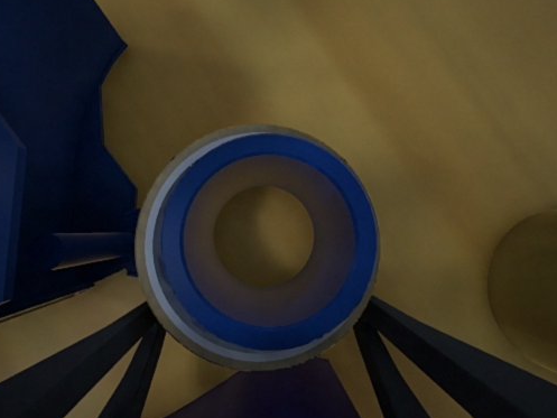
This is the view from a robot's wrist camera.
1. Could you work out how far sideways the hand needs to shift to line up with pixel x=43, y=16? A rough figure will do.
left: 9 cm
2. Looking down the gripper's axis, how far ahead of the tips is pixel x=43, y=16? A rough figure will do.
about 4 cm
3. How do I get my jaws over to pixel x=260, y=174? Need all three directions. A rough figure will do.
right: 0 cm, up: 6 cm, forward: 2 cm
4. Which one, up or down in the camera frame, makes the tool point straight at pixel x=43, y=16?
up
